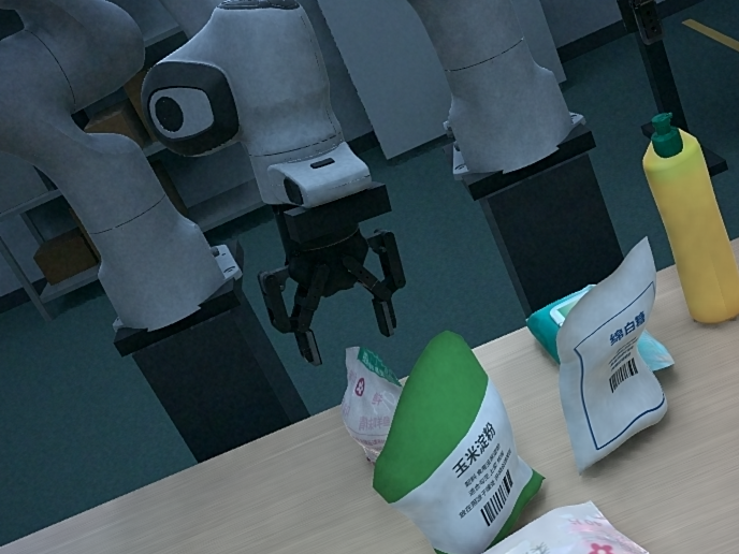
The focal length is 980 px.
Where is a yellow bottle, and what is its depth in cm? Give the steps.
Pixel: (716, 287)
Edges: (668, 235), (721, 218)
Span in pixels = sqrt((721 - 668)**2 + (235 - 218)**2) = 56 px
Real span ~ 5.5 cm
Distance from the camera = focal length * real span / span in pixels = 980 * 5.5 / 56 = 96.2 cm
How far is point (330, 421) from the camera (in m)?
1.19
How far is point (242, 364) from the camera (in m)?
1.29
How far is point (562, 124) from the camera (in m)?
1.25
